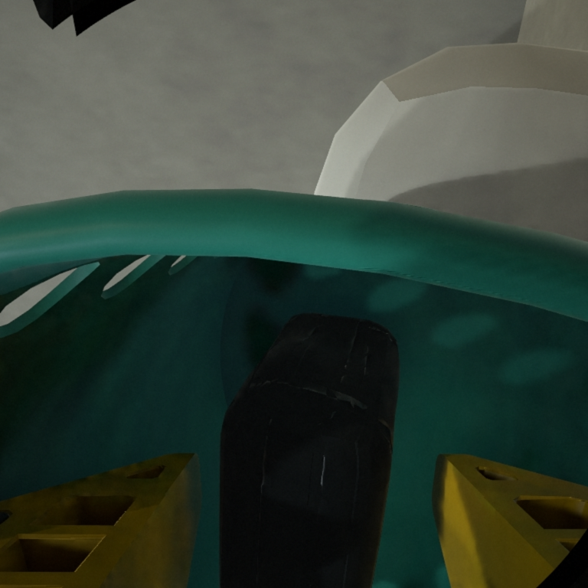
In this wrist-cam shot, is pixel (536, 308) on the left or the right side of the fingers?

right

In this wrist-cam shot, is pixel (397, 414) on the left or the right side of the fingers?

right

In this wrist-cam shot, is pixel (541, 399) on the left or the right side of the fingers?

right

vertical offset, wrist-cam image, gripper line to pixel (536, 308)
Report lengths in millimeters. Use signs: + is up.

19

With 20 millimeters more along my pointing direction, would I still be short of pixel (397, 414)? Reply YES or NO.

YES

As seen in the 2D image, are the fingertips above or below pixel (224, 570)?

above

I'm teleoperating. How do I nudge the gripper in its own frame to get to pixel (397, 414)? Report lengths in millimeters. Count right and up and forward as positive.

(26, -16, 42)

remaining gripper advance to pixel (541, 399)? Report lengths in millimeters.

35

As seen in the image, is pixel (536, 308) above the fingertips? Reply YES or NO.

YES

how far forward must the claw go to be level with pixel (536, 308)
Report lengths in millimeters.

38

